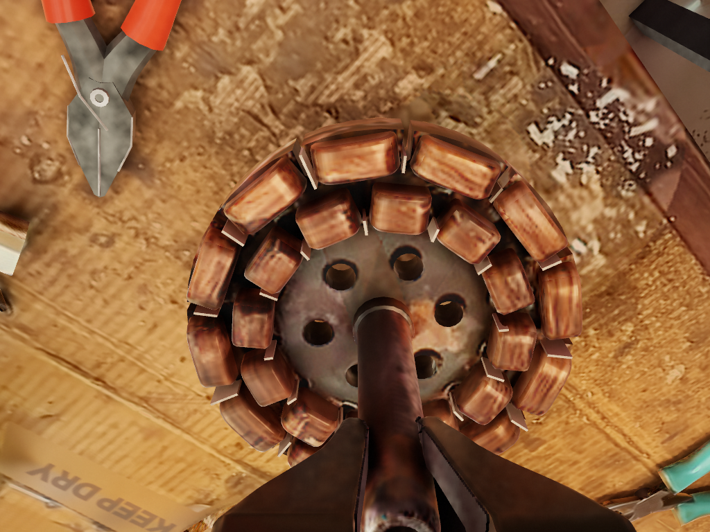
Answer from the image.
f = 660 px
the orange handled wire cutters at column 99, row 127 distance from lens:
23.9 centimeters
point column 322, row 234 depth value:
19.1 centimeters
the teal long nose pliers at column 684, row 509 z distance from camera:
40.9 centimeters
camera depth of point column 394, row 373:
17.4 centimeters
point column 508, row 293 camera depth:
19.9 centimeters
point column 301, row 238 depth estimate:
20.4 centimeters
